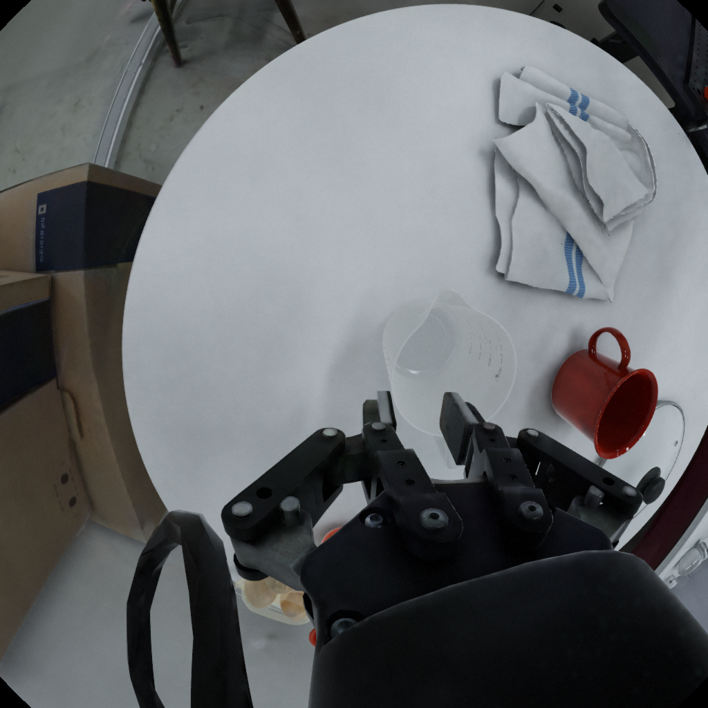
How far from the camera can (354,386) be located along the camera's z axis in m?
0.279

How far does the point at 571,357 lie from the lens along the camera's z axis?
0.916 feet

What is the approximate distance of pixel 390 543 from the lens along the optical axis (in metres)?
0.070

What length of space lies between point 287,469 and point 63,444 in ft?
2.253

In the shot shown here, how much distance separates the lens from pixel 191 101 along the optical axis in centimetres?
77.0

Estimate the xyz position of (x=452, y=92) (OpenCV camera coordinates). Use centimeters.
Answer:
(8.3, -21.9, 20.8)

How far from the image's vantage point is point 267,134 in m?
0.213

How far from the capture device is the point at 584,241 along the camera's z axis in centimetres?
23.3

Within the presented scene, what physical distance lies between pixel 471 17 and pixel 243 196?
280 millimetres

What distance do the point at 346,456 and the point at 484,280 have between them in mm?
208

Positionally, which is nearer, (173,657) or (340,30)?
(340,30)

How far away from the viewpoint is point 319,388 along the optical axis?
0.911 feet

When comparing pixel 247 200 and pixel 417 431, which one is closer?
pixel 247 200

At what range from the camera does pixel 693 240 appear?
0.832 feet

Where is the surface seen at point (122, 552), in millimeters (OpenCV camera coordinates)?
(-556, 475, 553)

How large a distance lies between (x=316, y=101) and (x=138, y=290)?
21.6cm

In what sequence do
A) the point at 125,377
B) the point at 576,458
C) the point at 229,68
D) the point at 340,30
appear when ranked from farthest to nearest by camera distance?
the point at 229,68
the point at 125,377
the point at 340,30
the point at 576,458

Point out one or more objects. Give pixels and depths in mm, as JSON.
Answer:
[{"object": "white tea towel", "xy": [569, 207], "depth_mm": 219}, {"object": "wooden chair", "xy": [170, 30], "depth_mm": 505}, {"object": "red mug", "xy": [617, 393], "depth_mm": 271}]
